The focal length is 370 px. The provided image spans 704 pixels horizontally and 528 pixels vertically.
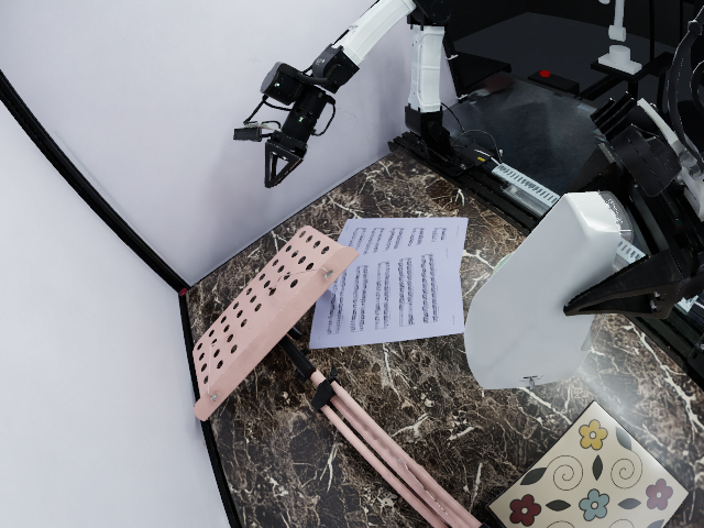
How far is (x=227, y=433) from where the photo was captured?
1.988ft

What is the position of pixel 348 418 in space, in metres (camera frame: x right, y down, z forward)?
(-0.006, 0.226, 0.503)

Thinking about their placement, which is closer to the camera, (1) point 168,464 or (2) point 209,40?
(1) point 168,464

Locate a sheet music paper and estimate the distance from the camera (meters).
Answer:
(392, 278), 0.695 meters

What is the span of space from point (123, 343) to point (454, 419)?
59.2 cm

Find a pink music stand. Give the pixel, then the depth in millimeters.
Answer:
[279, 307], 653 millimeters

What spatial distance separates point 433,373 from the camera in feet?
1.79

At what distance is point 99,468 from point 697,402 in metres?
0.83

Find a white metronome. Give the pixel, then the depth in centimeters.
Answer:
(573, 249), 18.6 centimeters

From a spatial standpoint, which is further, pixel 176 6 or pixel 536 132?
pixel 536 132

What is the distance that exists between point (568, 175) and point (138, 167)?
0.99 metres

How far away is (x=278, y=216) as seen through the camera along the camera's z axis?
1.02 m

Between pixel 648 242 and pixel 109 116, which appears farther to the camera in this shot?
pixel 109 116

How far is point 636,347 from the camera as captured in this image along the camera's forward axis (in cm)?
43.0

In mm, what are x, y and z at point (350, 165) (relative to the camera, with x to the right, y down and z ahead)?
(-5, -278, 1011)

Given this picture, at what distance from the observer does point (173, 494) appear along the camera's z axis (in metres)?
0.44

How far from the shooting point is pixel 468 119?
0.95m

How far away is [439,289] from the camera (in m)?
0.64

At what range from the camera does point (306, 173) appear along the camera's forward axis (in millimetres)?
972

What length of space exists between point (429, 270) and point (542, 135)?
1.585ft
